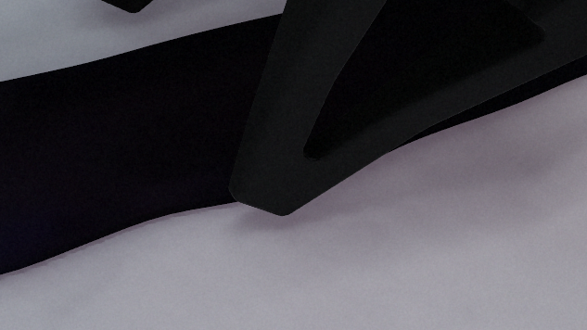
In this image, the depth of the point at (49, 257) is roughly 24 cm.
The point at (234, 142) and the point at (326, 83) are 5 cm apart.
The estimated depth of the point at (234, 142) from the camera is 27 cm.
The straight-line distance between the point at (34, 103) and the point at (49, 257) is 5 cm.
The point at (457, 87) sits 24 cm from the camera.
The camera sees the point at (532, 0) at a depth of 23 cm.
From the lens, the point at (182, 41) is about 31 cm away.
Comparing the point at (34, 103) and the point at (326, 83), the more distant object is the point at (34, 103).
